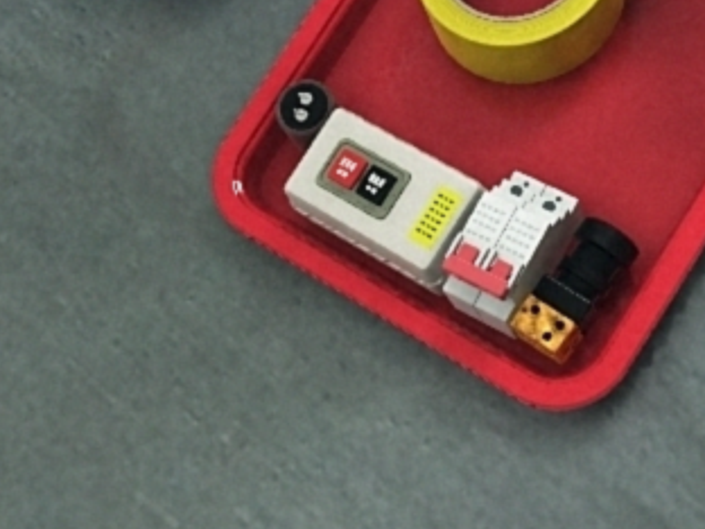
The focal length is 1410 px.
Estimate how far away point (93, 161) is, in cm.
84.2
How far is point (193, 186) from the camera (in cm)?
82.1
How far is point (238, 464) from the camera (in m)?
0.77
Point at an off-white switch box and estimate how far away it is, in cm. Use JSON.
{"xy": [419, 222], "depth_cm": 72.2}
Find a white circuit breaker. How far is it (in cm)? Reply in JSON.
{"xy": [538, 238], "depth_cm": 69.6}
